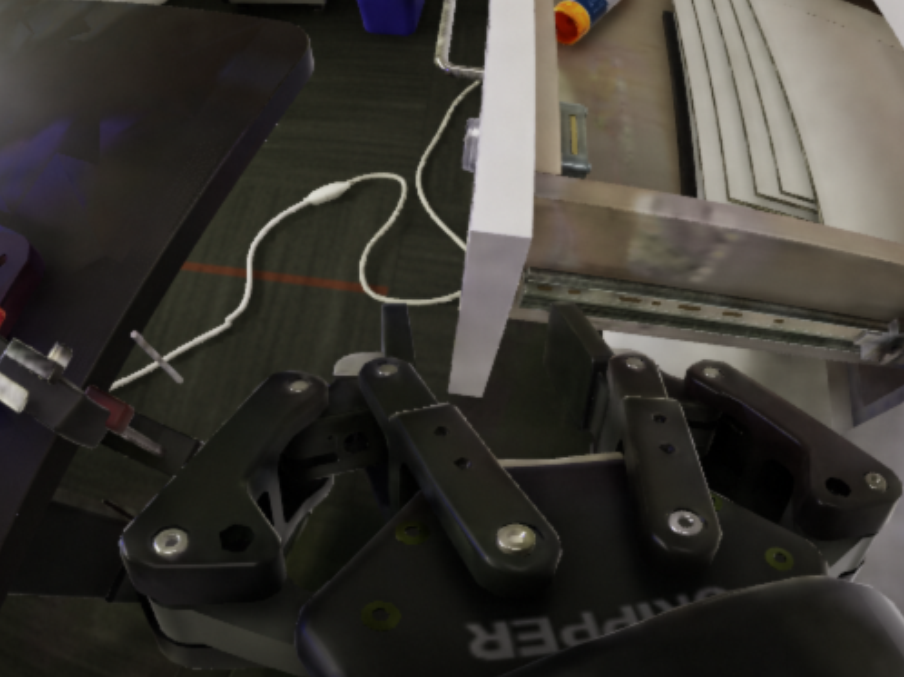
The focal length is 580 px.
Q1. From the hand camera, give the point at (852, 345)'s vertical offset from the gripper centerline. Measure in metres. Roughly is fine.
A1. Just 0.04 meters down.

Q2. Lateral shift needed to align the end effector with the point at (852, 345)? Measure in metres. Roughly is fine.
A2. My estimate is 0.22 meters right.

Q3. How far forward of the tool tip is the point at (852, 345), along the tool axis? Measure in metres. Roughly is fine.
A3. 0.05 meters ahead.

